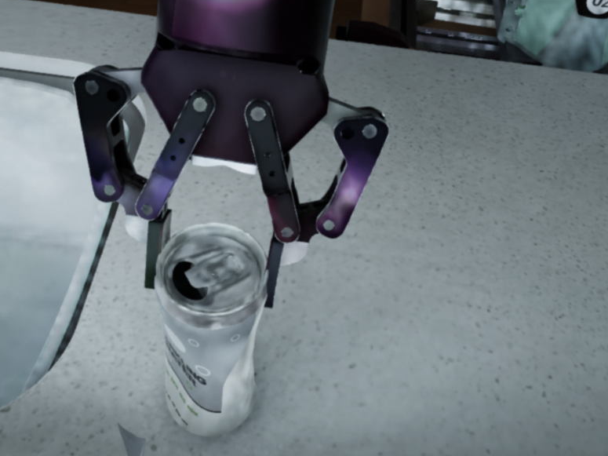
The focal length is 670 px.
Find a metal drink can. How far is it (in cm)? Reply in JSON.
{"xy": [218, 397], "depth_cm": 36.7}
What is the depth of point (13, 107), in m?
0.70
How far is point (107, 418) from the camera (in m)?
0.45
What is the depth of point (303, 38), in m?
0.27
